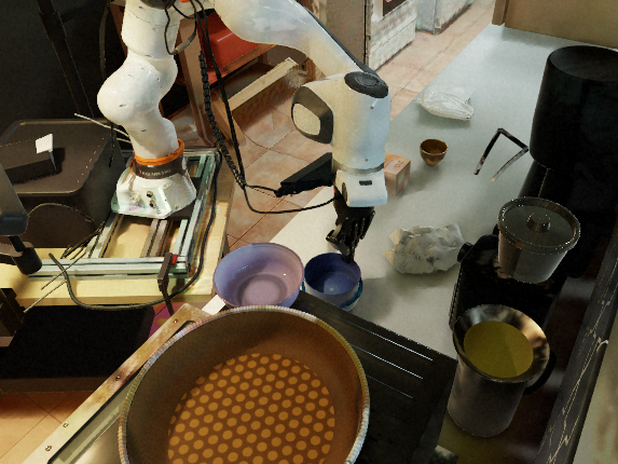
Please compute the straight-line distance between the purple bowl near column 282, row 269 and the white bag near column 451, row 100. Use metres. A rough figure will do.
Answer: 1.00
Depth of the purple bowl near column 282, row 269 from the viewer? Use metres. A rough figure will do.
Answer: 0.72
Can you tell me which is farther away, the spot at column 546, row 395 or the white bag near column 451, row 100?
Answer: white bag near column 451, row 100
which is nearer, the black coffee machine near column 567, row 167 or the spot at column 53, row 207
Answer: black coffee machine near column 567, row 167
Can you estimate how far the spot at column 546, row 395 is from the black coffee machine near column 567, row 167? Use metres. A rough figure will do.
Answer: 0.39
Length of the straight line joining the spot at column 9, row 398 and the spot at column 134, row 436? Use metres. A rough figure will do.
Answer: 1.76
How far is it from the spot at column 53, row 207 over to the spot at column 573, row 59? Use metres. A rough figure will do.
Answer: 1.18
